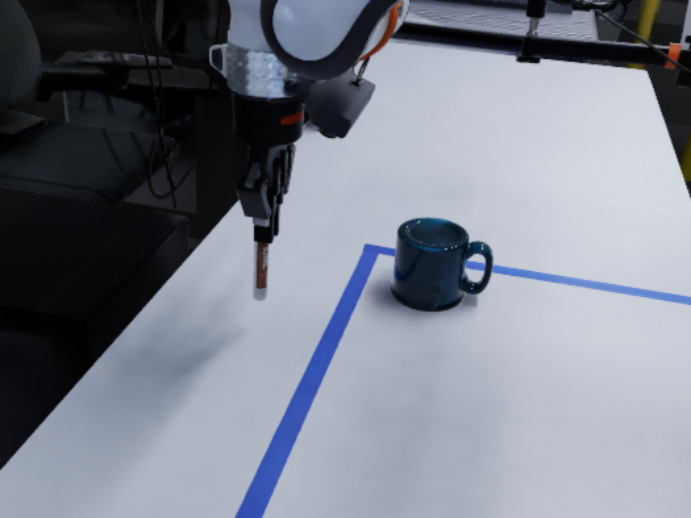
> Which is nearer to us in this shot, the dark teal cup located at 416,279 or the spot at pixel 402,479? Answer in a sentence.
It looks like the spot at pixel 402,479 is nearer.
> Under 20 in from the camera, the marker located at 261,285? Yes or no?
no
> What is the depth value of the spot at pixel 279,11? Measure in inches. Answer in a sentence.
It's 25.8 in away.
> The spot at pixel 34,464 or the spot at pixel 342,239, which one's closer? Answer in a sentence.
Pretty sure it's the spot at pixel 34,464.
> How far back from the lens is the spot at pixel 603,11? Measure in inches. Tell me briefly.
31.4 in or so.
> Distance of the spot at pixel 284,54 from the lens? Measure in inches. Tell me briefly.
Close to 26.5 in.
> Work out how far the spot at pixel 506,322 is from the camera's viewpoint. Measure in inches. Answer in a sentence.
Its depth is about 40.6 in.
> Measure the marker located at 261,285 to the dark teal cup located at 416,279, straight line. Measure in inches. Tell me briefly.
Just about 8.2 in.
